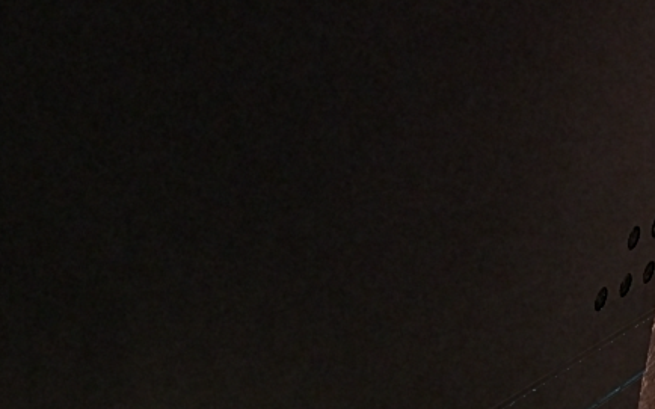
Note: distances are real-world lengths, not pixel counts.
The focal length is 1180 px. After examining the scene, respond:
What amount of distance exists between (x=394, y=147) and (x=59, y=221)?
3.23 inches

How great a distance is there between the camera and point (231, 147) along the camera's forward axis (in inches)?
7.86

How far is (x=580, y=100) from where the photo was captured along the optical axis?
0.29 metres

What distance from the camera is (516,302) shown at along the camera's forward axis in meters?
0.30

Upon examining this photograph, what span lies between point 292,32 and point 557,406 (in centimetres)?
17.0

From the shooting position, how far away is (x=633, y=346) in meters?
0.36

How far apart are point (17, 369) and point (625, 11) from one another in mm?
186

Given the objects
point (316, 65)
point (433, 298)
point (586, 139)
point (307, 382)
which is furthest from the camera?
point (586, 139)

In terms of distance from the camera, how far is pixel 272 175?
210 mm

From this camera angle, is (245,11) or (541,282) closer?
(245,11)

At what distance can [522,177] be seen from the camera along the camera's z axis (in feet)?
0.92

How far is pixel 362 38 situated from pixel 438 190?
0.05 meters

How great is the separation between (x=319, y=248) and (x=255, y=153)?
30mm

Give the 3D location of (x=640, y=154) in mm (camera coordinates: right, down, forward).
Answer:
(87, -14, 328)

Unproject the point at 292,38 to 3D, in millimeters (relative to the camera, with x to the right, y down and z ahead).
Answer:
(-6, -28, 204)

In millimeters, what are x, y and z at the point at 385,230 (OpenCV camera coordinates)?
(12, 5, 242)

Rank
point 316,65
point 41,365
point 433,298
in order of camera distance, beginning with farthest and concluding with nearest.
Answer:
point 433,298 > point 316,65 > point 41,365

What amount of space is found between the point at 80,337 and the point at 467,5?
0.353 ft

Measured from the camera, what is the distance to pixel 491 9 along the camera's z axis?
0.25 meters

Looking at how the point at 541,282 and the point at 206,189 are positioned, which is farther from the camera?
the point at 541,282

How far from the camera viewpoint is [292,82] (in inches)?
8.15

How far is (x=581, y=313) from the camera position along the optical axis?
1.075 ft

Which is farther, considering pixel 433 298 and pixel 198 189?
pixel 433 298
